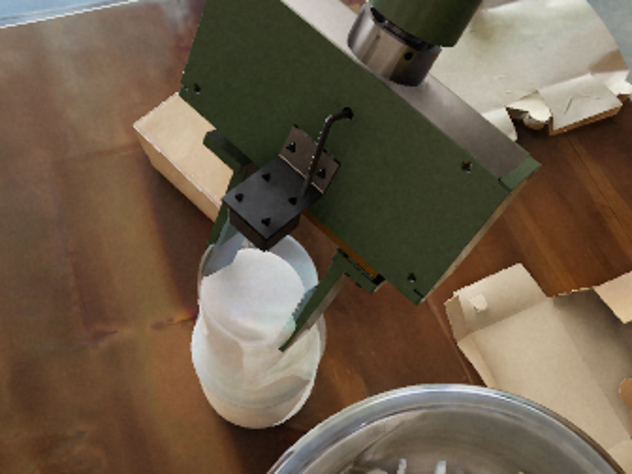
* **depth offset the flattened cardboard box @ <612, 386> relative to the clear plastic cup @ <243, 279>:** 0.208 metres.
* **depth offset point <140, 352> relative to point <309, 126>:** 0.264 metres.
* **Distance (point <309, 126>, the flattened cardboard box @ <612, 386>):** 0.435 metres.
* **viewer distance to point <606, 211>:** 0.626 metres.
* **depth reading for point <170, 145>:** 0.559 metres.
* **depth of point <23, 373>:** 0.514 metres.
